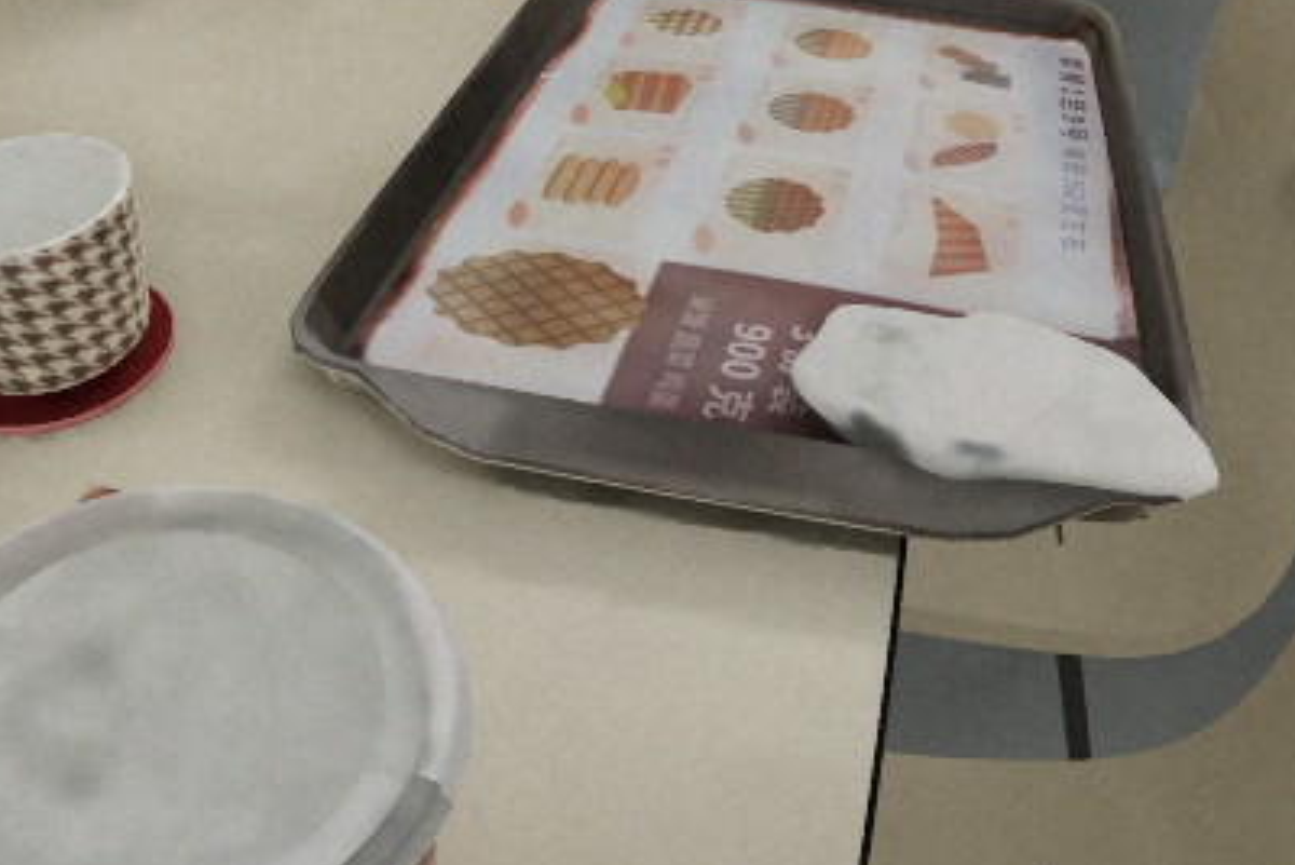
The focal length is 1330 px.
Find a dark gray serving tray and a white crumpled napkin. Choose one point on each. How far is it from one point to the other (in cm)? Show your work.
Dark gray serving tray: pixel (467, 406), depth ≈ 38.6 cm
White crumpled napkin: pixel (1047, 413), depth ≈ 36.0 cm
Difference in the image plane ≈ 16.4 cm
Depth difference = 38.6 - 36.0 = 2.6 cm
Straight-line distance = √(difference in the image plane² + depth difference²) = √(16.4² + 2.6²) = 16.6 cm
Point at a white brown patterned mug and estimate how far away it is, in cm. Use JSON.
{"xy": [40, 306], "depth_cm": 38.3}
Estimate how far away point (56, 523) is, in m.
0.20
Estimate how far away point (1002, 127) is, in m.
0.57
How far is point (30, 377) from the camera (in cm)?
39.7
